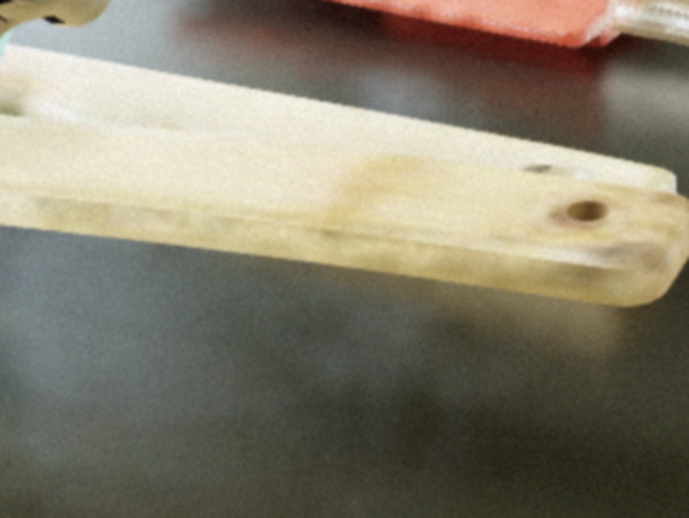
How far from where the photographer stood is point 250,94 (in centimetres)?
51.5

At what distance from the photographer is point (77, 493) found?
1.311ft

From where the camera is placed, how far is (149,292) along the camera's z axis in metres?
0.46

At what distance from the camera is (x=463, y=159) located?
493mm

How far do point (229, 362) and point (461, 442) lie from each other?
1.49 inches

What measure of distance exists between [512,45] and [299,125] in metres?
0.09

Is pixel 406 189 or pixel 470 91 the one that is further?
pixel 470 91

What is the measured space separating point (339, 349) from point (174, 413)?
0.107 feet

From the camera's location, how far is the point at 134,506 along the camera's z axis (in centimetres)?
39.7

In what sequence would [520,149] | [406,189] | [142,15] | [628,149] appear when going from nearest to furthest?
[406,189], [520,149], [628,149], [142,15]

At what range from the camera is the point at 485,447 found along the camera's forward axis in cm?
42.0

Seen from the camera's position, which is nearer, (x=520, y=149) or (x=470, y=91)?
(x=520, y=149)

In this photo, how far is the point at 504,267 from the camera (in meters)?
0.40

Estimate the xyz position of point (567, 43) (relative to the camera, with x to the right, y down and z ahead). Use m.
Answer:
(0.040, -0.038, 0.564)

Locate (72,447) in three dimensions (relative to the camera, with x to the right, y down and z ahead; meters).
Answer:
(-0.035, 0.024, 0.412)

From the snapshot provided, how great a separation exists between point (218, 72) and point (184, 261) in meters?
0.09

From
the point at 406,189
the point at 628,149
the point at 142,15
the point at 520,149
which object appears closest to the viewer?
the point at 406,189

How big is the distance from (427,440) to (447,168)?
0.04 meters

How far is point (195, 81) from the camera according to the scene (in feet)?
1.70

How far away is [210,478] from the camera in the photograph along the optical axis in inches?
15.98

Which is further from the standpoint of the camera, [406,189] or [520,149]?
[520,149]

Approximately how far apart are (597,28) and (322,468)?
18.0 centimetres

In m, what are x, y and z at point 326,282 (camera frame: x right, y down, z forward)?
(-0.003, 0.003, 0.469)
